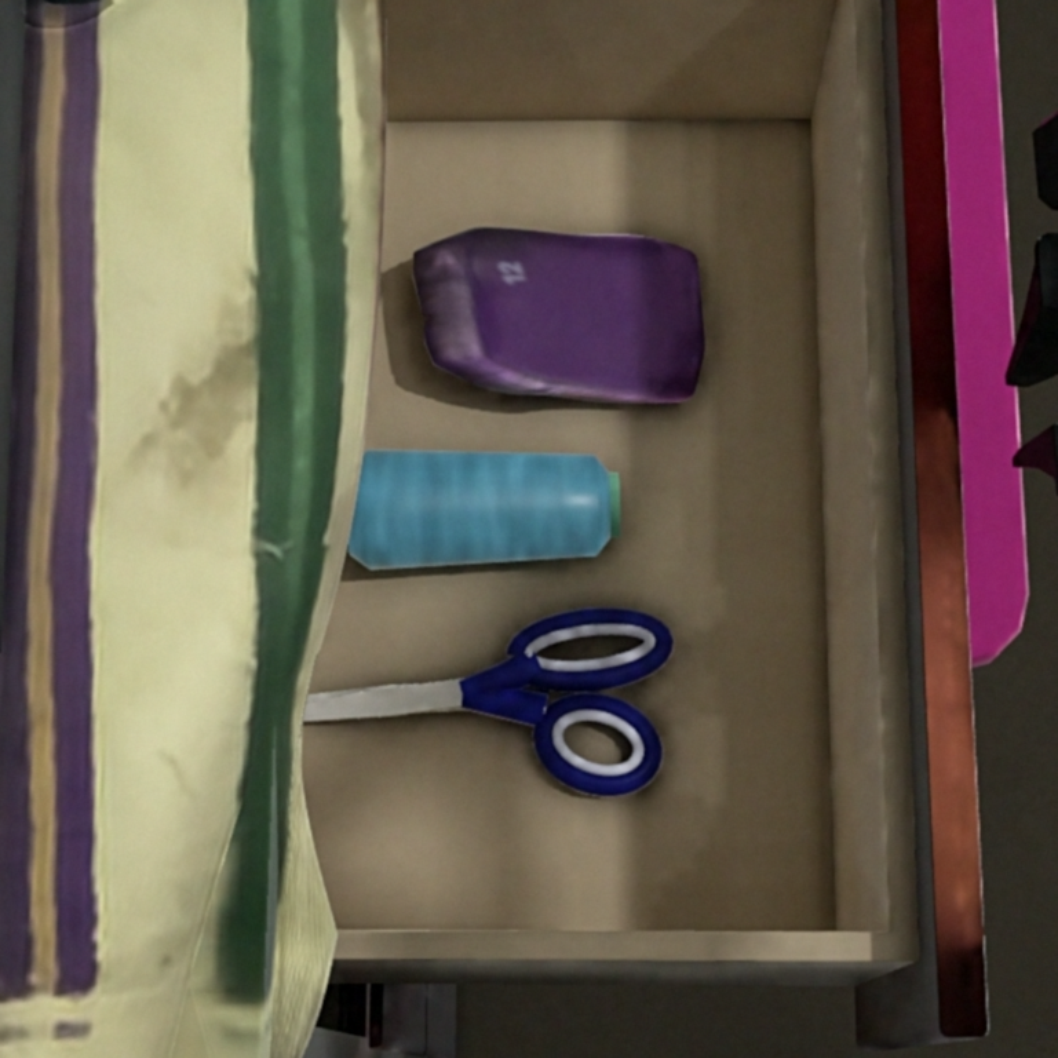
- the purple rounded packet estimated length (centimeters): 12.7
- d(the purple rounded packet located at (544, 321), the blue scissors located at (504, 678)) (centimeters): 15.7
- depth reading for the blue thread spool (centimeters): 88.1
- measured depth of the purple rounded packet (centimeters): 91.8
